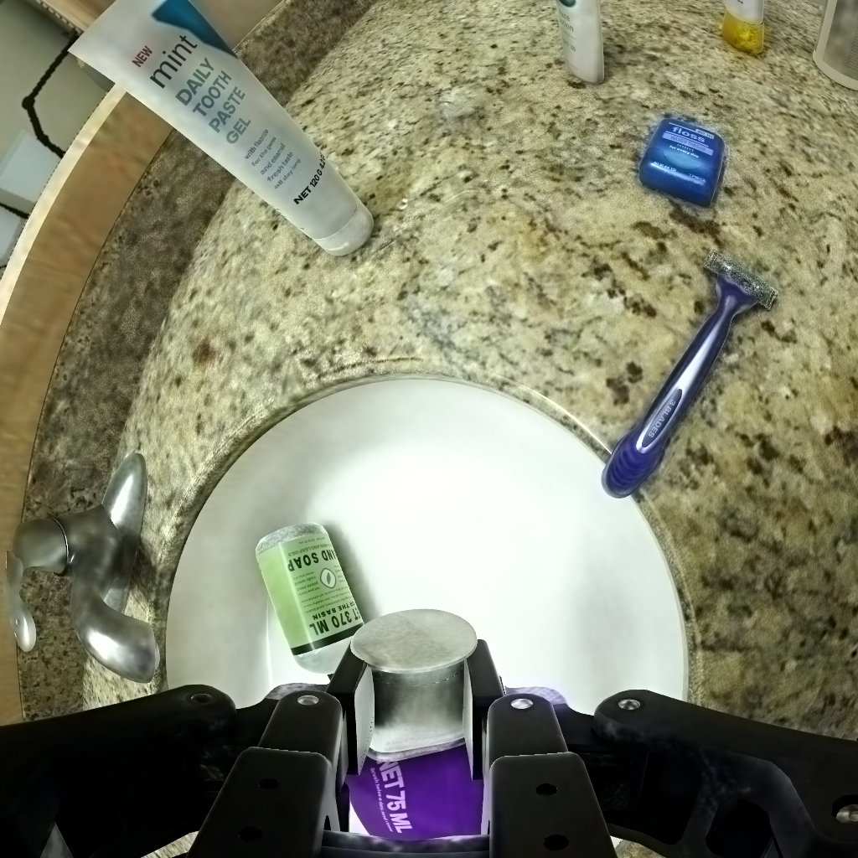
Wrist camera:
Query: wrist view, fingers at the dark blue razor, up or down?
Result: up
Query: The distance from the gripper fingertips to the blue floss container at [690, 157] is what?
Result: around 254 millimeters
Query: Is the dark blue razor located at the right of the gripper, in this picture? (Y/N)
Result: Y
Query: Along the gripper's forward direction, how far do the fingertips have left to the faucet handle?
Result: around 99 millimeters
Query: Which way is the faucet handle, left or right of the gripper jaws?
Result: left
Query: Determine whether the green soap bottle at [303, 574] is within 170 millimeters of the end-effector fingertips. (Y/N)
Result: N
